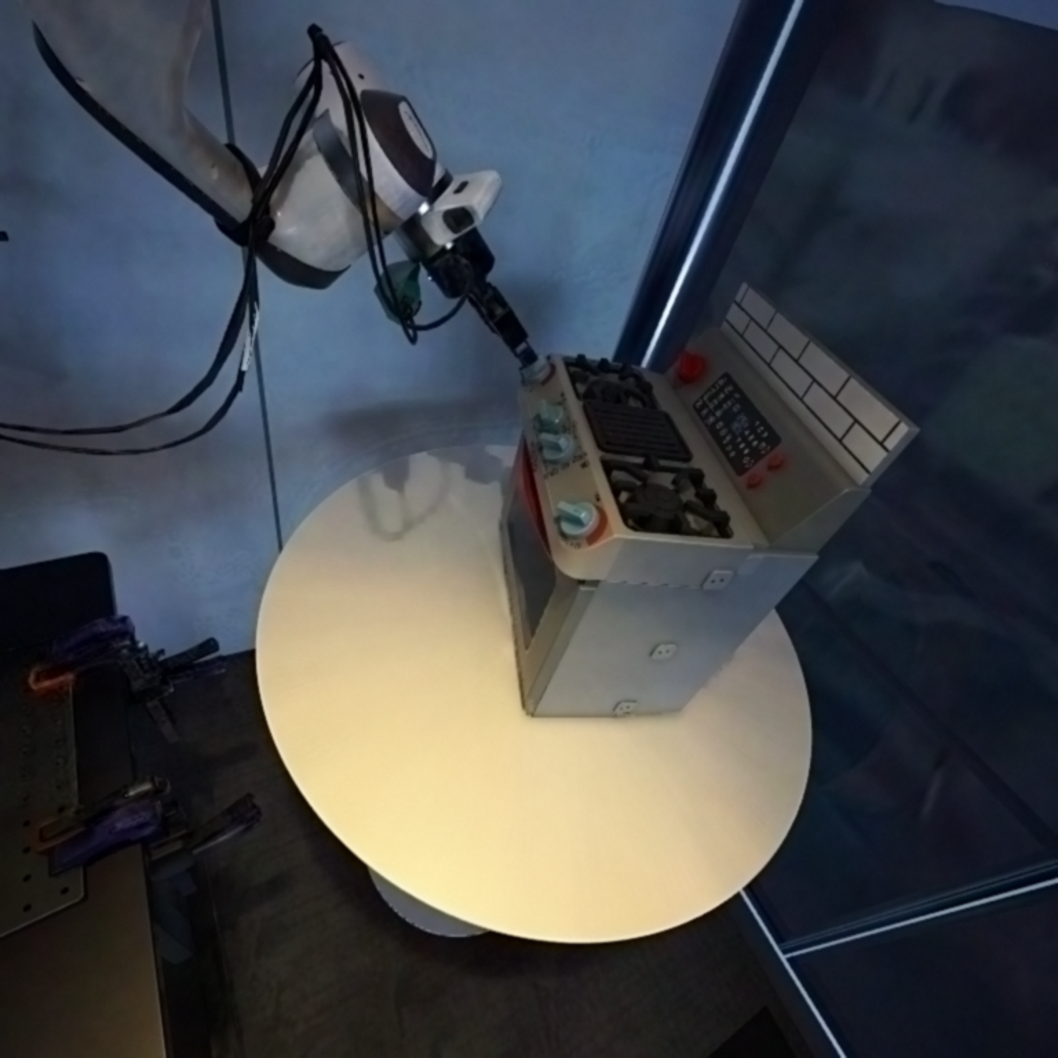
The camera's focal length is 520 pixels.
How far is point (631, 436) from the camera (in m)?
0.615
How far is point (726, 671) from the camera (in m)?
0.876
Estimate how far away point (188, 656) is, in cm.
70.3
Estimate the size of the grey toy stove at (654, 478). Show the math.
Physical span ≈ 53.9 cm
Edge pixels: (516, 639), (793, 319)
Span in pixels = sqrt((793 - 516)^2 + (639 - 319)^2) = 423 px
